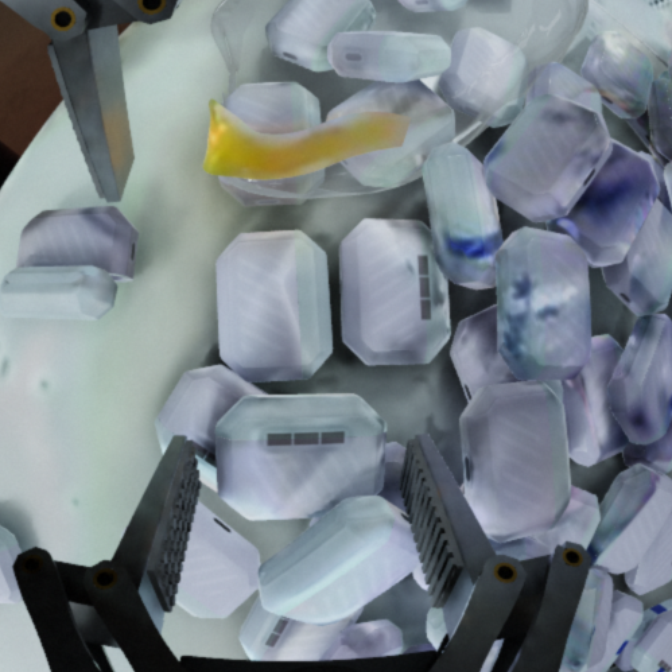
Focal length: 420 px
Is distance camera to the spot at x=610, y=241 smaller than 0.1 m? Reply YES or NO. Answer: NO
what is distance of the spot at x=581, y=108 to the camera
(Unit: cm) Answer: Roughly 13.5 cm from the viewpoint.
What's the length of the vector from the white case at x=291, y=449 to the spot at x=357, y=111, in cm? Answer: I'd say 13.6 cm.
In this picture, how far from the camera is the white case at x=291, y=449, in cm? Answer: The depth is 13.0 cm.
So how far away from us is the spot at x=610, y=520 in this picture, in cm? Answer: Estimated at 16.3 cm.
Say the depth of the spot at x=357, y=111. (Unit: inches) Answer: 6.3 in or so.
